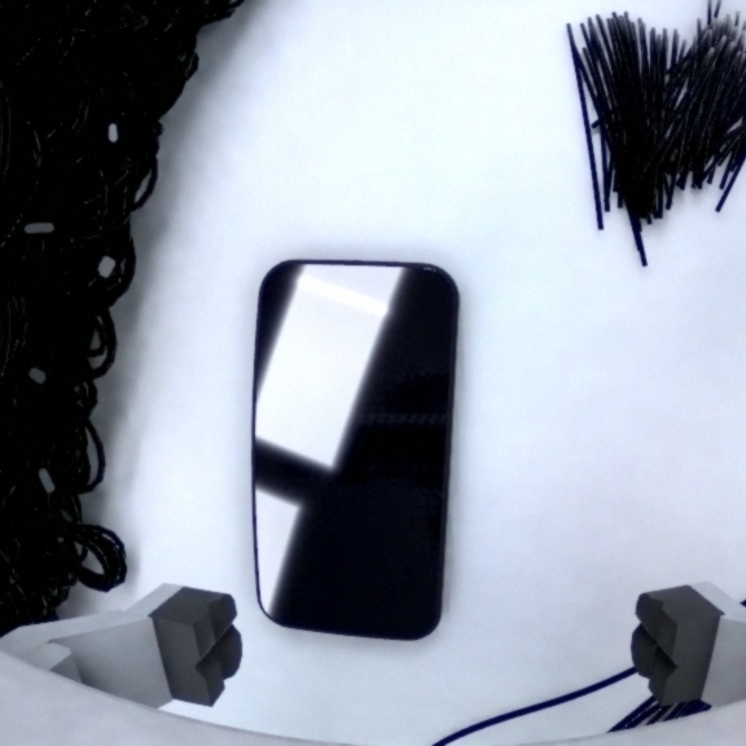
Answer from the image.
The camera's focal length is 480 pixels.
How much farther forward along the gripper's pointing direction is the surface at (637, 440) than the fingertips, in centimetres? Tell me briefly. -> About 8.9 cm, forward only.
What's the vertical misalignment between the gripper heading and the black smartphone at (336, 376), seen in the wrist cam, in centimetres? Tell me briefly. -> 5.0 cm up relative to the gripper axis.
Lateral shift needed to align the end effector with the black smartphone, in centimetres? Tell me briefly. -> Probably 3.4 cm left.
